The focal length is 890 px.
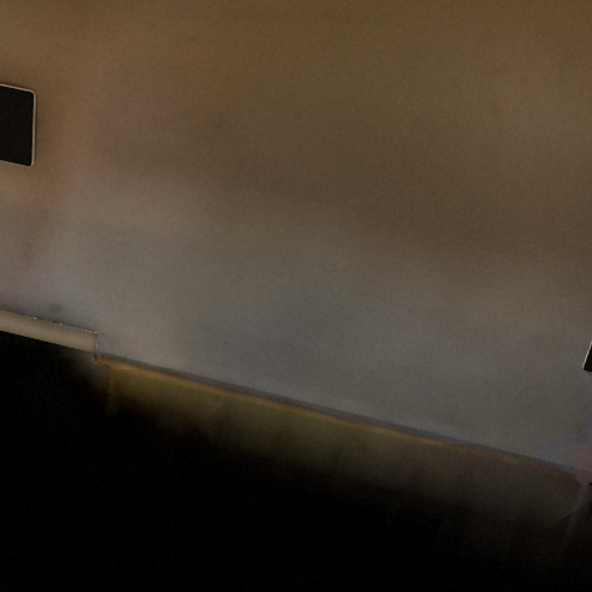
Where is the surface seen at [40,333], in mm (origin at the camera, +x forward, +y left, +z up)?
(1462, 426, -63)

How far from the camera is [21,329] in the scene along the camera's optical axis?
146.4 cm

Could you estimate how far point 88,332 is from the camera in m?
1.445

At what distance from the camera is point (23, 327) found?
1.462 metres

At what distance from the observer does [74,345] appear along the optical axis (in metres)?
1.462

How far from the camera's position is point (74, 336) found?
1453 mm

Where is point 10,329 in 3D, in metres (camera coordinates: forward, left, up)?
(1.468, 0.479, -0.056)

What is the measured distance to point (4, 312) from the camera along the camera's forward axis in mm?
1454

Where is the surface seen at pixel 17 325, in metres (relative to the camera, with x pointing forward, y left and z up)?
(1.462, 0.465, -0.050)

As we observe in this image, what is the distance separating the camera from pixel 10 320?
1.460m

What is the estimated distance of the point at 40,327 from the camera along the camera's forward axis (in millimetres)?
1457

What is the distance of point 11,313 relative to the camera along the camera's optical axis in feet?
4.767
